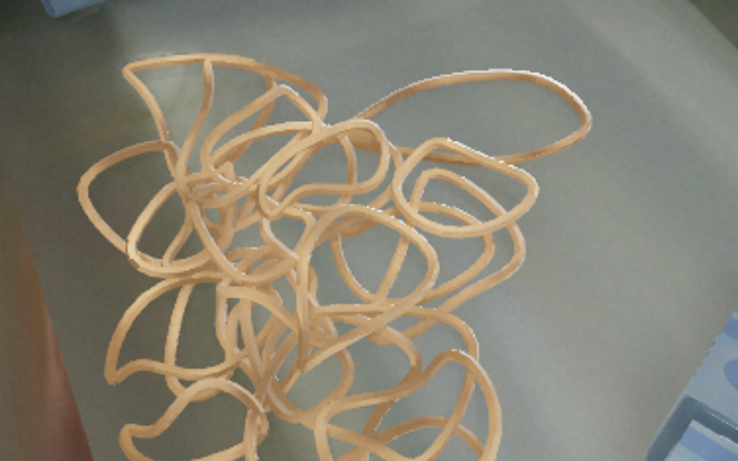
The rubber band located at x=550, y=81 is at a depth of 8.0 in.
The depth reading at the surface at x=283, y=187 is 7.0 in.
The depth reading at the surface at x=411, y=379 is 6.1 in.
